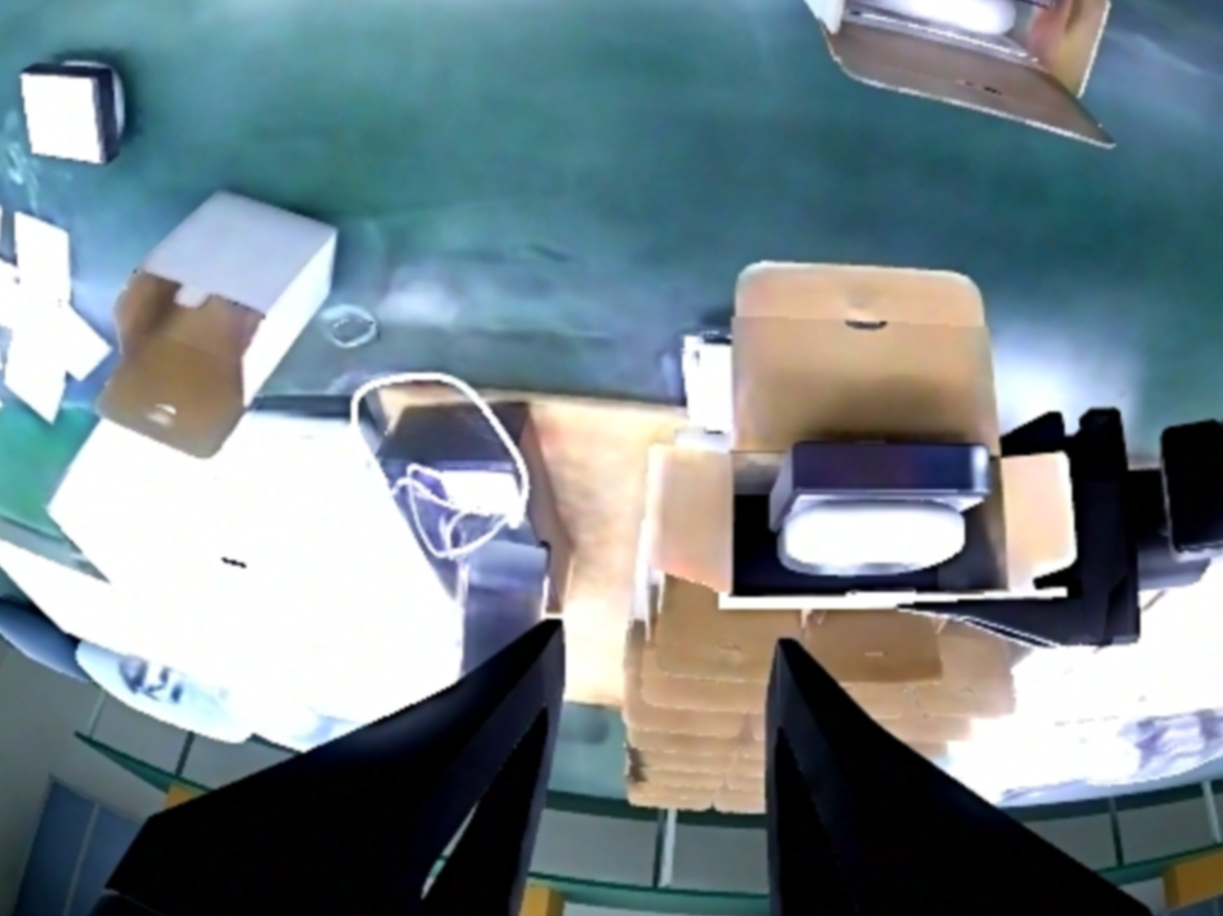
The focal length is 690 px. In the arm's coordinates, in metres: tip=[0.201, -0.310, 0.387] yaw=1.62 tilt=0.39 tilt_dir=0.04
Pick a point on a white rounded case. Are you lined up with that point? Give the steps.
White rounded case: pixel (814, 539)
Where the gripper would land: (716, 74)
Offset right in the picture ≈ 0.044 m
Offset up in the picture ≈ -0.077 m
Picture right, in the arm's axes = (cos(yaw), sin(yaw)) = (cos(1.62), sin(1.62)) = (-0.049, 0.999)
Picture up, in the arm's axes = (-sin(yaw), cos(yaw)) = (-0.999, -0.049)
Move = offset right · picture right + offset up · picture up = 0.044 · (-0.049, 0.999) + (-0.077) · (-0.999, -0.049) = (0.075, 0.048) m
Target = tip + move = (0.201, -0.310) + (0.075, 0.048) = (0.276, -0.262) m
Distance to move = √(0.075² + 0.048²) = 0.089 m
Lined up (within 0.02 m)? 0.089 ≥ 0.02, so no
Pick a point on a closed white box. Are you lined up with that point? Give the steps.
Closed white box: pixel (288, 544)
Where the gripper would land: (716, 74)
Offset right in the picture ≈ -0.285 m
Offset up in the picture ≈ -0.273 m
Picture right, in the arm's axes = (cos(yaw), sin(yaw)) = (cos(1.62), sin(1.62)) = (-0.049, 0.999)
Picture up, in the arm's axes = (-sin(yaw), cos(yaw)) = (-0.999, -0.049)
Move = offset right · picture right + offset up · picture up = -0.285 · (-0.049, 0.999) + (-0.273) · (-0.999, -0.049) = (0.287, -0.271) m
Target = tip + move = (0.201, -0.310) + (0.287, -0.271) = (0.488, -0.581) m
Distance to move = √(0.287² + (-0.271)²) = 0.395 m
Lined up (within 0.02 m)? 0.395 ≥ 0.02, so no
